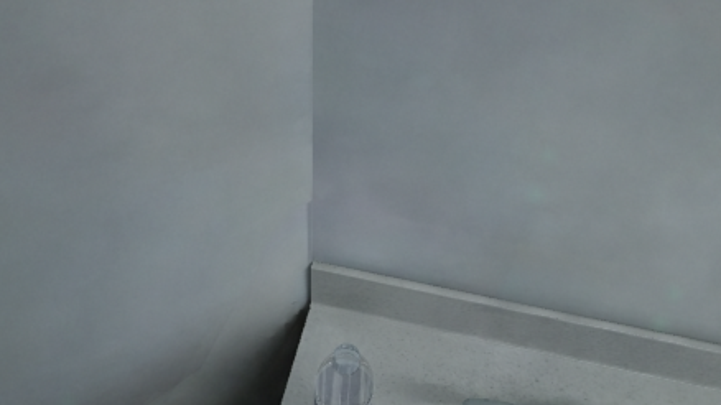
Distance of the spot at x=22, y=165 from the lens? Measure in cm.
It's about 70.9 centimeters away.
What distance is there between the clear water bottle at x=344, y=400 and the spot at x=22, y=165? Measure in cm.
42.8 centimeters
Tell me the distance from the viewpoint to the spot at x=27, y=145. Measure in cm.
69.7 centimeters or so.
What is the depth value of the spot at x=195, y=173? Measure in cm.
85.7 centimeters from the camera.
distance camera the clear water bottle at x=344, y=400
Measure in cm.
Roughly 87.1 centimeters from the viewpoint.
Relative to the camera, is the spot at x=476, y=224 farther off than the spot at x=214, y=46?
yes
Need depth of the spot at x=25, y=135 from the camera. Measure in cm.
68.8 centimeters or so.
